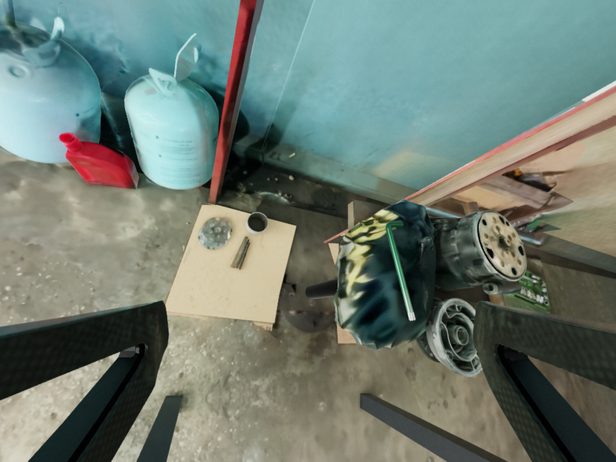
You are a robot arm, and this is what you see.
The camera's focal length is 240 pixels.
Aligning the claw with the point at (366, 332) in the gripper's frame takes 68 mm right and 164 mm down.
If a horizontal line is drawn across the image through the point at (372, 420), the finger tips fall above it.
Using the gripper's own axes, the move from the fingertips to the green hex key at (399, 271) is 113 mm right, 84 mm down and 245 mm forward.
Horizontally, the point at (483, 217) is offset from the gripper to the right.
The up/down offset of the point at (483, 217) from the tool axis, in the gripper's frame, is 18 mm down.
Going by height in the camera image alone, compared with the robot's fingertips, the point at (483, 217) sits higher.
